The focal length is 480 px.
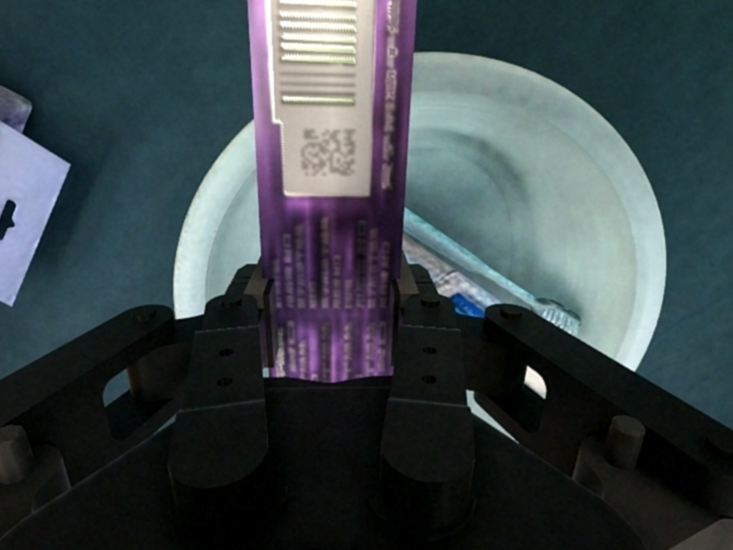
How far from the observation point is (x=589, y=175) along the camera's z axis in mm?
238

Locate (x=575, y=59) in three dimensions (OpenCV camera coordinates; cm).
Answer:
(12.5, -12.9, 28.6)

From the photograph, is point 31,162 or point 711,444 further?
point 31,162

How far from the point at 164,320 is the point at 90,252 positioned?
0.267m

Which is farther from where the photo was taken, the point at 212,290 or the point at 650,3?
the point at 650,3

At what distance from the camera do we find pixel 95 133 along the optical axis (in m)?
0.296

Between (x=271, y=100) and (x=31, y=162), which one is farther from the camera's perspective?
(x=31, y=162)

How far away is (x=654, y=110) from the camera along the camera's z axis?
29.9 cm

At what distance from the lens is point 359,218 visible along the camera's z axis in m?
0.125

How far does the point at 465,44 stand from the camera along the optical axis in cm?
28.1

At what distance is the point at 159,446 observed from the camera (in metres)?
0.072

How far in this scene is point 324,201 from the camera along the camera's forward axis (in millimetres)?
123

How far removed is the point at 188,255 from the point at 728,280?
370 mm

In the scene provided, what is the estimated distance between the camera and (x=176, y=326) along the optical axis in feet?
0.372

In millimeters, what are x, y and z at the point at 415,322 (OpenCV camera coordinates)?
(11, 11, 107)

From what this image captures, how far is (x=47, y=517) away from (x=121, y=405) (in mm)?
51

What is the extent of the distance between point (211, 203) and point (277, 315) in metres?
0.108
